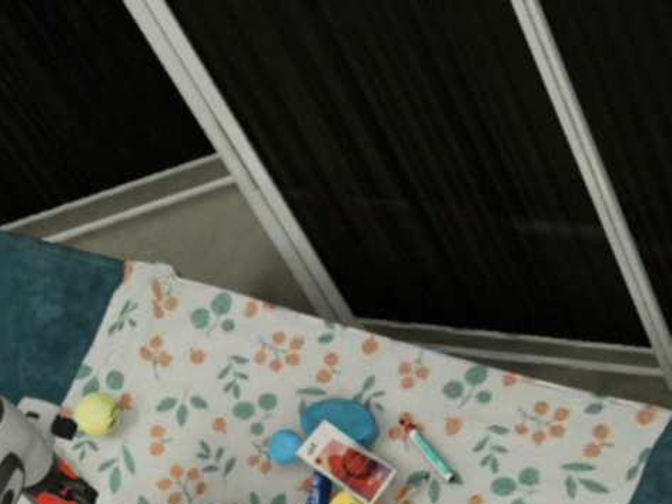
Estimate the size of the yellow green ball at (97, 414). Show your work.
Real span ≈ 6.5 cm
Opposite edges: (97, 392), (97, 435)
Span in the image = 435 − 392 = 43 px
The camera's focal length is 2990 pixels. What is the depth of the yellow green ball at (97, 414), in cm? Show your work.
Depth = focal length × real span ÷ span in the image = 2990 × 6.5 ÷ 43 = 452.0 cm
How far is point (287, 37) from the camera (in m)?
4.299
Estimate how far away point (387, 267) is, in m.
4.960
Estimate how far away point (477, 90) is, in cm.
429.7
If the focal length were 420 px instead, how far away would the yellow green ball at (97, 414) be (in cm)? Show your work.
Depth = focal length × real span ÷ span in the image = 420 × 6.5 ÷ 43 = 63.5 cm
